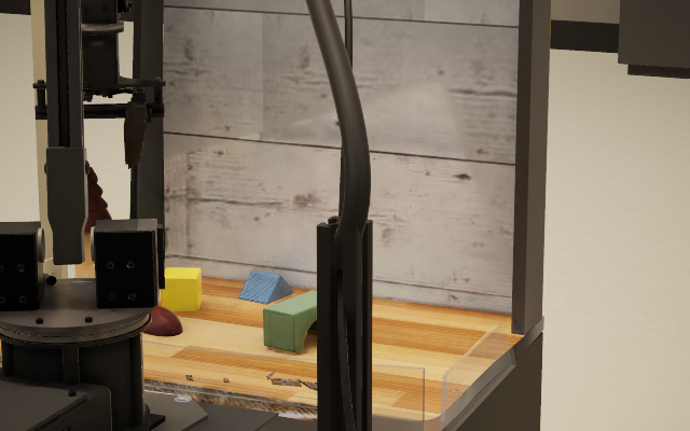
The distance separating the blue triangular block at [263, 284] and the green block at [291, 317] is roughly 0.14 m.
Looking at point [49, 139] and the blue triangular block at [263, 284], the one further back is the blue triangular block at [263, 284].
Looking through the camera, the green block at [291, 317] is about 1.30 m away.
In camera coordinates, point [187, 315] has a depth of 1.40 m.
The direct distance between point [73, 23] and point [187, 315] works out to 0.40 m.
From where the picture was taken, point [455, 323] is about 1.38 m away.
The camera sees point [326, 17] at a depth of 0.85 m.
